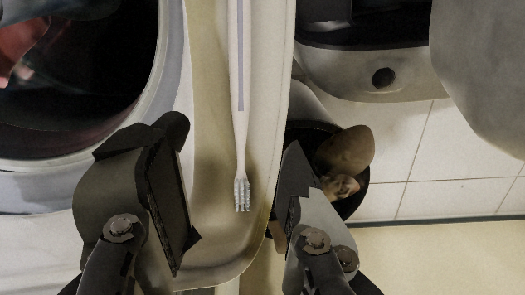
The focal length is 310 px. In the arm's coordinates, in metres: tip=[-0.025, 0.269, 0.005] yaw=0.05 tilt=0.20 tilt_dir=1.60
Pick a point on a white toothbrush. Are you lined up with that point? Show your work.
White toothbrush: pixel (239, 118)
Going straight down, the gripper lands at: (239, 88)
Gap right in the picture ~ 0.000 m
Gap up in the picture ~ -0.021 m
Picture right, in the arm's axes = (cos(yaw), sin(yaw)) = (cos(0.05), sin(0.05)) = (0.999, 0.050)
Picture up, in the arm's axes = (-sin(yaw), cos(yaw)) = (-0.050, 0.999)
Move = gap right * picture right + gap up * picture up = 0.000 * (0.999, 0.050) + (-0.021) * (-0.050, 0.999) = (0.001, -0.021) m
Target = tip + move = (-0.025, 0.269) + (0.001, -0.021) = (-0.024, 0.248) m
Length of the move = sqrt(0.001**2 + (-0.021)**2) = 0.021 m
Lined up (within 0.02 m)? 0.021 >= 0.02, so no
